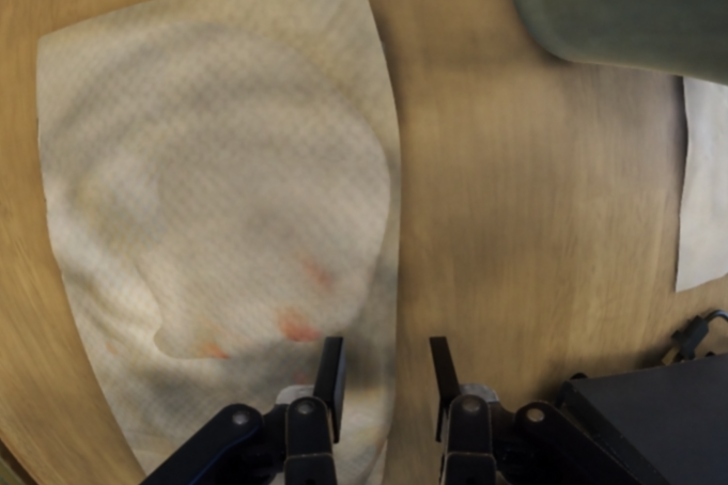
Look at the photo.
Q1. What left-right shift would put the TCP in line with the black power cord @ column 679, row 351 in inches? Just the number. Use signs: + is right.
A1. 7.9

Q2. which direction should the robot hand go, and how much, to face point column 551, row 246 straight on
Measure in inches. Just the number. Use signs: + is right and up.
A2. [3.0, 1.5]

Q3. How far should the fingers shift up or down, in the wrist frame, to be in line with the black power cord @ column 679, row 351 in inches? Just the number. Count up as positive.
A3. -1.4

Q4. is the gripper right of point column 517, row 402
A4. No.

Q5. I need to center on point column 544, row 65. Shift left or right?
A5. right

Q6. wrist cam says up or down from the tool axis for point column 544, row 65?
A6. up

